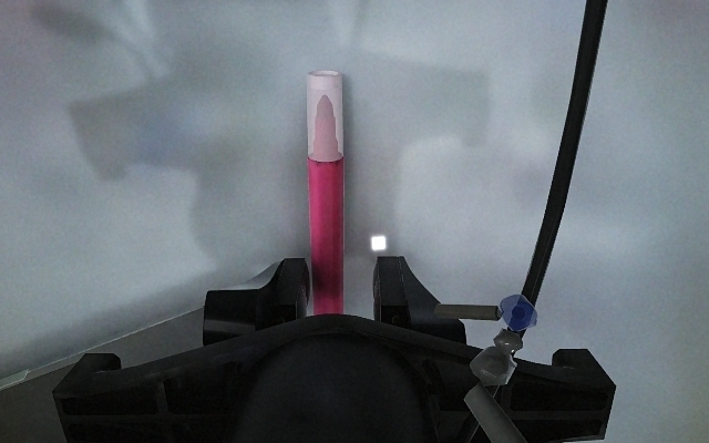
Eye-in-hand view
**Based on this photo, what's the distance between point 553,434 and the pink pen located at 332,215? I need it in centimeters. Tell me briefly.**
roughly 11.1 centimetres

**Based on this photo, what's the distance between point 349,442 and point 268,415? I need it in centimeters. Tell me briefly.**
roughly 2.1 centimetres

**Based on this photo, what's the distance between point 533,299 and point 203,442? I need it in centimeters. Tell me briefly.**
roughly 11.2 centimetres

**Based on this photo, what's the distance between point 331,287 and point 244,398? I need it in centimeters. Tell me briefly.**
roughly 9.8 centimetres

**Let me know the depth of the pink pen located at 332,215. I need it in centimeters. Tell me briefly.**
It's 19.4 centimetres away.

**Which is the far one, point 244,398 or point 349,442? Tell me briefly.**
Looks like point 244,398.

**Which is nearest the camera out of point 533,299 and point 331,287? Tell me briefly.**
That's point 533,299.

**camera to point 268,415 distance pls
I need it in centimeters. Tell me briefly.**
Close to 10.2 centimetres.

